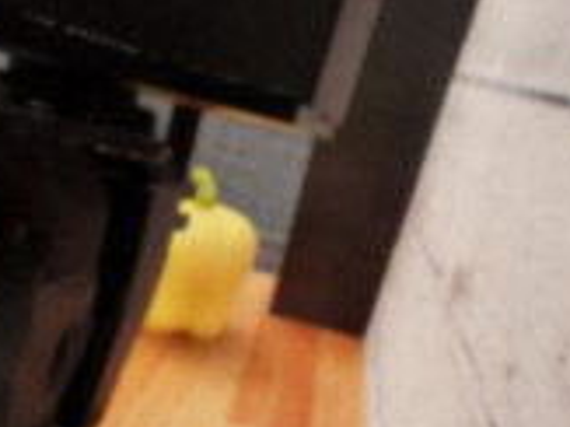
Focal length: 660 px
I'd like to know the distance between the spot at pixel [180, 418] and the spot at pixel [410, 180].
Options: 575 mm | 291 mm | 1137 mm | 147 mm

147 mm

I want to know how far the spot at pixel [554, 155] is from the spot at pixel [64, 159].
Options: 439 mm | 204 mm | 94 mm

94 mm

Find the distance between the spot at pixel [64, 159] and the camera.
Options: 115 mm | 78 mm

78 mm

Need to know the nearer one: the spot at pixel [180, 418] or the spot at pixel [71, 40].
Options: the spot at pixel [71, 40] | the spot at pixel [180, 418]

the spot at pixel [71, 40]

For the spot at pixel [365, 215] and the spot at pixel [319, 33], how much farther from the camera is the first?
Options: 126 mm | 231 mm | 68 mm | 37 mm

231 mm

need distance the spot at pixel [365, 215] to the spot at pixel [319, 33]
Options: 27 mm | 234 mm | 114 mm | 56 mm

234 mm

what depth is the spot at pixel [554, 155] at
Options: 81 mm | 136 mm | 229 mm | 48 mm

136 mm

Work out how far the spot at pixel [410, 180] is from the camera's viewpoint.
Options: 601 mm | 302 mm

302 mm

